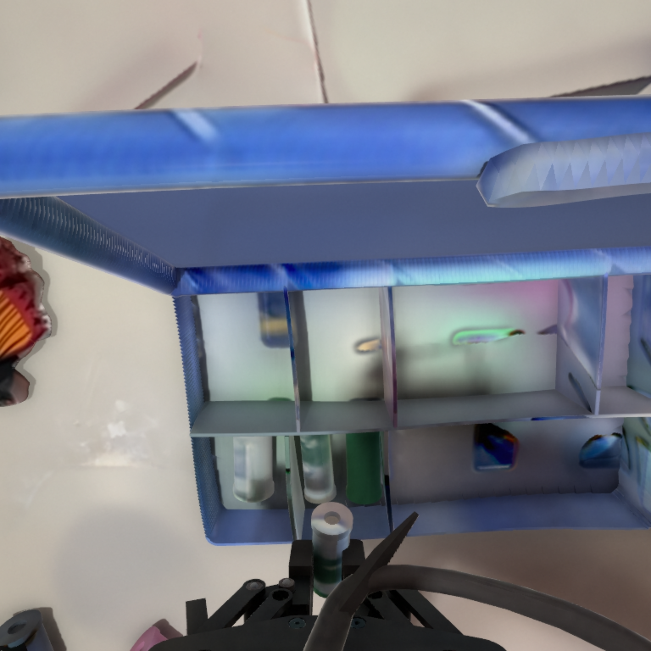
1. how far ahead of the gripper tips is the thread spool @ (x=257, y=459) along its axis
~3.5 cm
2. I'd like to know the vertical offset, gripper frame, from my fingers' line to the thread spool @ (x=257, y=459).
up: 2.8 cm
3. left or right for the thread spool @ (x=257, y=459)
left
